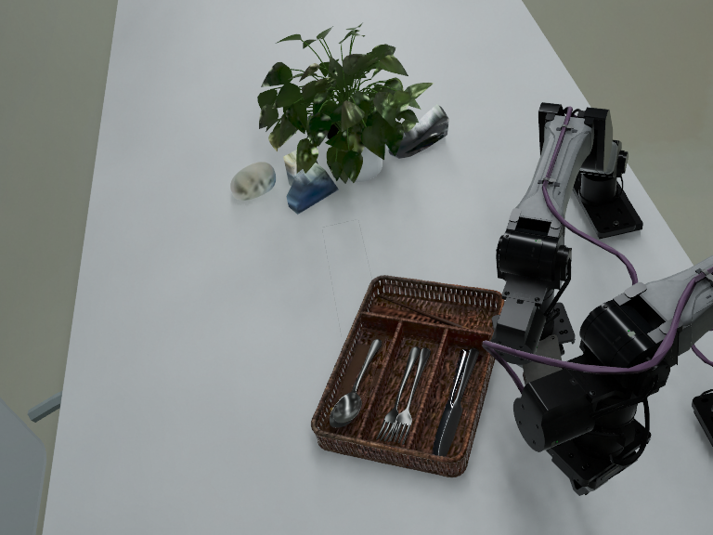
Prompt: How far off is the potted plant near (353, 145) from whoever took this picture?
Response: Estimated at 1553 millimetres.

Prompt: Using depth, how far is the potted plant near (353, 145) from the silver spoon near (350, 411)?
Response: Roughly 551 millimetres.

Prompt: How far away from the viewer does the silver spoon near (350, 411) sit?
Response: Approximately 1260 millimetres.

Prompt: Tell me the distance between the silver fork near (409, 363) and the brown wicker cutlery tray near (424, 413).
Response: I get 104 millimetres.

